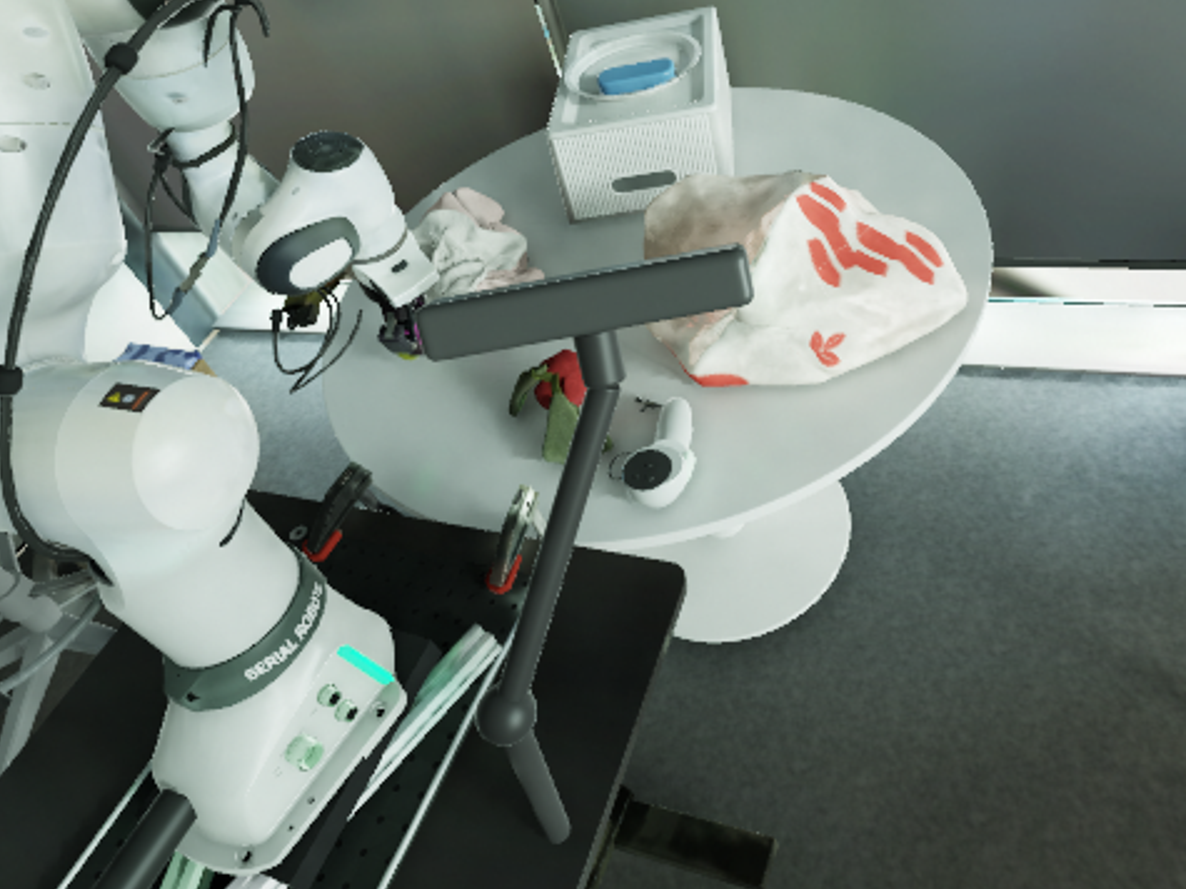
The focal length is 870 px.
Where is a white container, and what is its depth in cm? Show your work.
Location: (583, 81)
Endpoints: (569, 88), (698, 45)
Size in pixels = sqrt((698 - 569)^2 + (88 - 45)^2) = 136 px
True size ≈ 22.5 cm
Distance = focal length * true size / size in pixels = 870 * 22.5 / 136 = 143.9 cm
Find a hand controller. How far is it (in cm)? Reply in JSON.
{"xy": [672, 453], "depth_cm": 99.8}
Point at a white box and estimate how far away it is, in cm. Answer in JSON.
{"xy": [675, 121], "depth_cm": 131.0}
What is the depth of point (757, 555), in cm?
175.2
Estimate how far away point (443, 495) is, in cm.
106.6
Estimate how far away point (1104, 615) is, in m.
1.556
